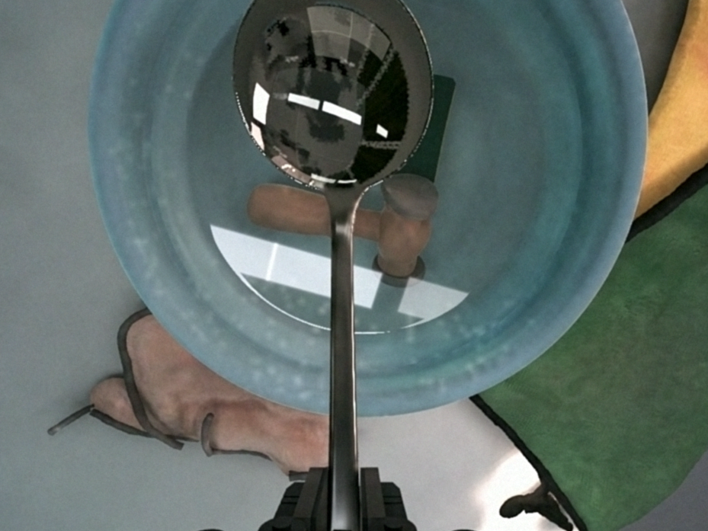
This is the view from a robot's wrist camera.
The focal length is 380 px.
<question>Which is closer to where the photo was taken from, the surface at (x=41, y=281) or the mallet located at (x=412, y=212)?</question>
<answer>The mallet located at (x=412, y=212)</answer>
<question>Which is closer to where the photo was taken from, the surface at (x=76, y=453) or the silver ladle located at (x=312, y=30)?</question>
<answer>The silver ladle located at (x=312, y=30)</answer>
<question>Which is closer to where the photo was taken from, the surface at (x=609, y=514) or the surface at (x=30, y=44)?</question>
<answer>The surface at (x=30, y=44)</answer>
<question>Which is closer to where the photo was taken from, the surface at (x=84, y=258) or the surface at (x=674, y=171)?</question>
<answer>The surface at (x=674, y=171)</answer>
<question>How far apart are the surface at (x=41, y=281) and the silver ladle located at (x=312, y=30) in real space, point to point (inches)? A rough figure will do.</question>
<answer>12in</answer>
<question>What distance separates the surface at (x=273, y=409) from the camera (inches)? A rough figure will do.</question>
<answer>12in</answer>
